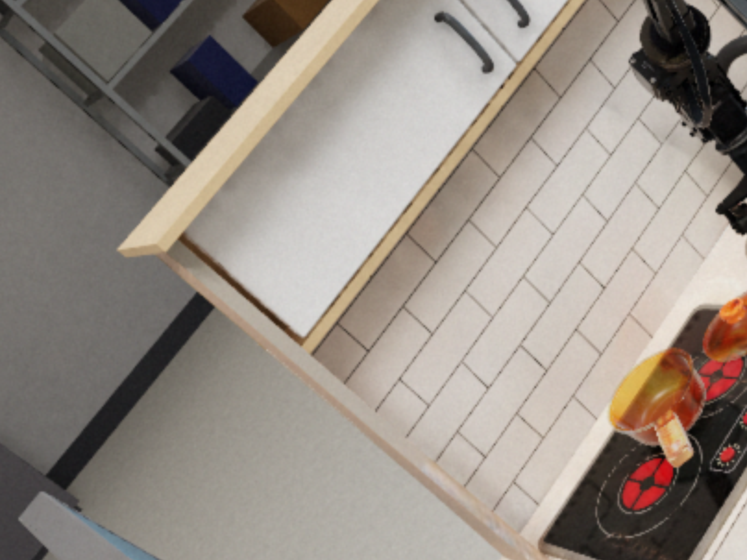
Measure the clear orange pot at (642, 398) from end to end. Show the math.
Real size: about 8.0 cm
Opposite edges: (641, 441), (692, 360)
Size in the image = sqrt((692 - 641)^2 + (441 - 360)^2) = 96 px
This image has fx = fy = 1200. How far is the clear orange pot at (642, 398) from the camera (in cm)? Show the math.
Depth = focal length * real size / size in the image = 1200 * 8.0 / 96 = 100.0 cm
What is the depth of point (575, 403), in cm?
111.1
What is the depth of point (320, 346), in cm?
98.4
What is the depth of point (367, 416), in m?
0.929
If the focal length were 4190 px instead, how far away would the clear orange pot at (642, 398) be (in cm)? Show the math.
Depth = focal length * real size / size in the image = 4190 * 8.0 / 96 = 349.2 cm
